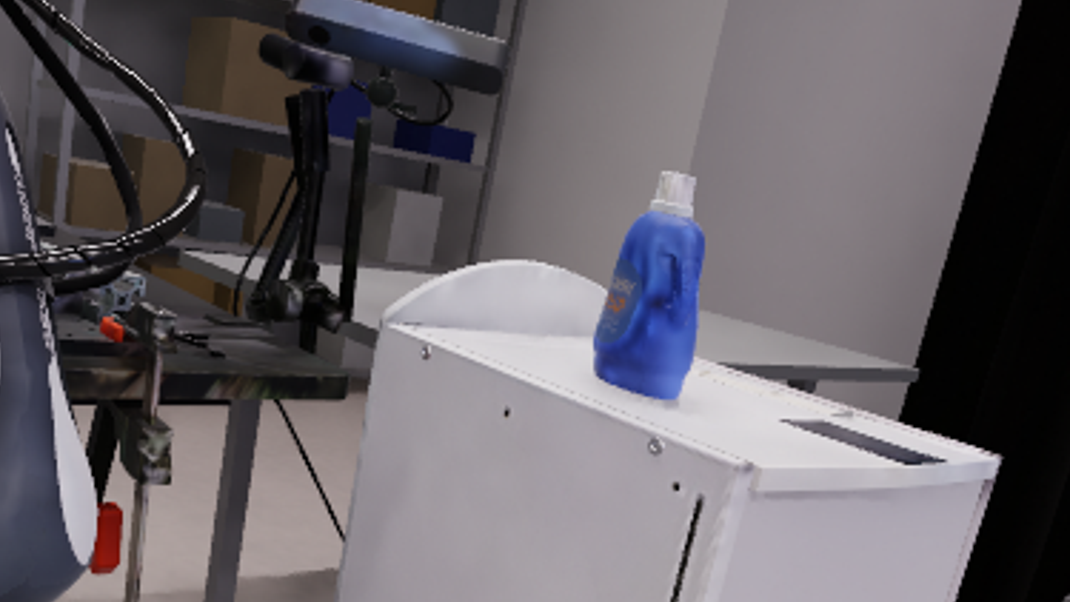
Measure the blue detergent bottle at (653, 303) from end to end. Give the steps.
True size ≈ 10.4 cm
Endpoints: (633, 393), (673, 214)
Size in pixels = √((673 - 633)² + (393 - 214)²) = 183 px
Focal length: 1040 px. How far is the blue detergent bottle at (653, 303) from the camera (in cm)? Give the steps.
Depth = focal length × true size / size in pixels = 1040 × 10.4 / 183 = 59.1 cm
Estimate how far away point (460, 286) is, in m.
0.720
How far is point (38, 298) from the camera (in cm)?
47.6
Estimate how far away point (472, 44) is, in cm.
80.8
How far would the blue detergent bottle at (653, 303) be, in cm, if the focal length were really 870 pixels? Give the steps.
Depth = focal length × true size / size in pixels = 870 × 10.4 / 183 = 49.4 cm
